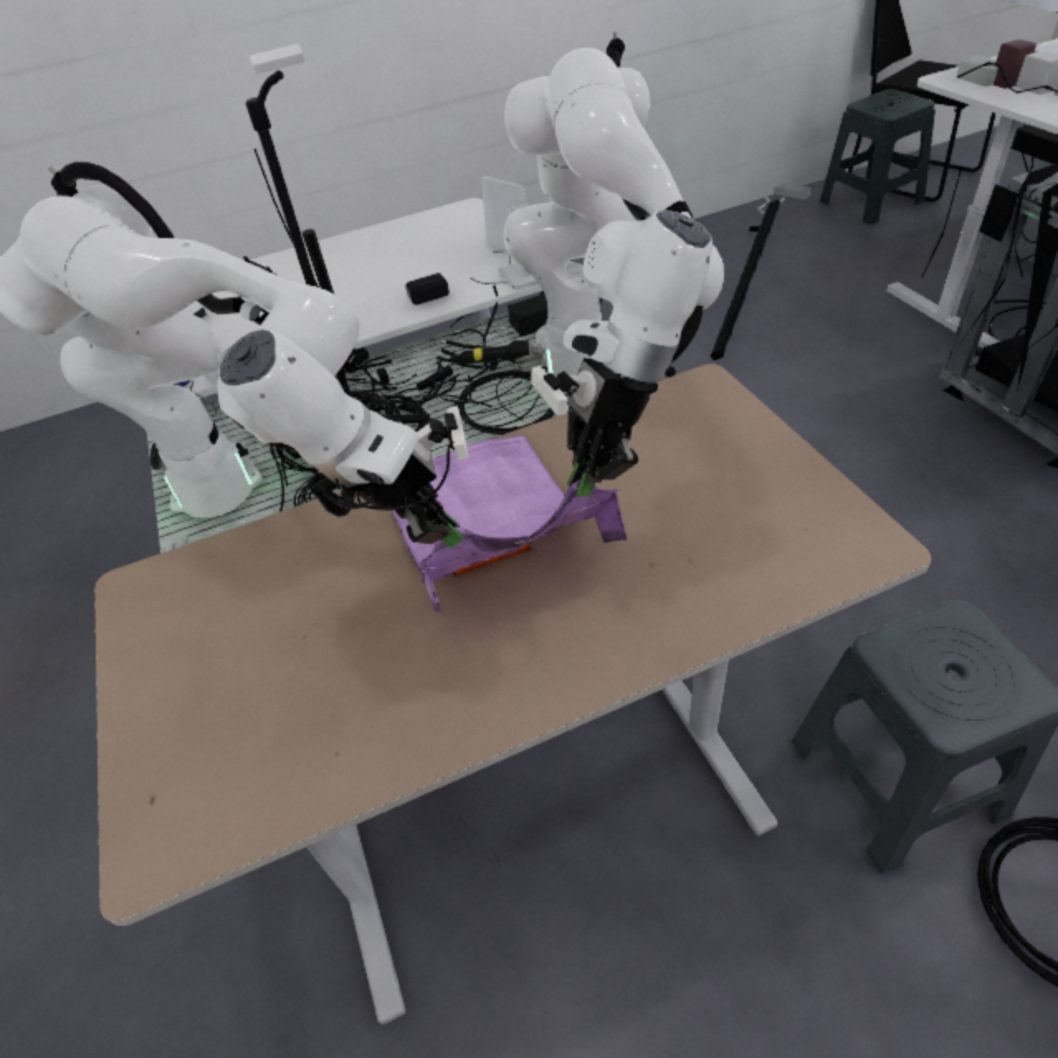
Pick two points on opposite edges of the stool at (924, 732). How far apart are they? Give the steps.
Actual size ~ 44.1 cm
Edge pixels: (852, 781), (1030, 661)
Size in the image = sqrt((1030 - 852)**2 + (781 - 661)**2) = 215 px
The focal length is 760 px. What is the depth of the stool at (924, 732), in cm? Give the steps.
Depth = focal length * actual size / size in the image = 760 * 44.1 / 215 = 155.9 cm
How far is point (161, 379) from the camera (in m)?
1.308
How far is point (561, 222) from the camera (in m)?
1.443
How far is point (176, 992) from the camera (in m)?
1.646
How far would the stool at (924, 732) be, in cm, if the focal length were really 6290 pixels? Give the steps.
Depth = focal length * actual size / size in the image = 6290 * 44.1 / 215 = 1290.2 cm
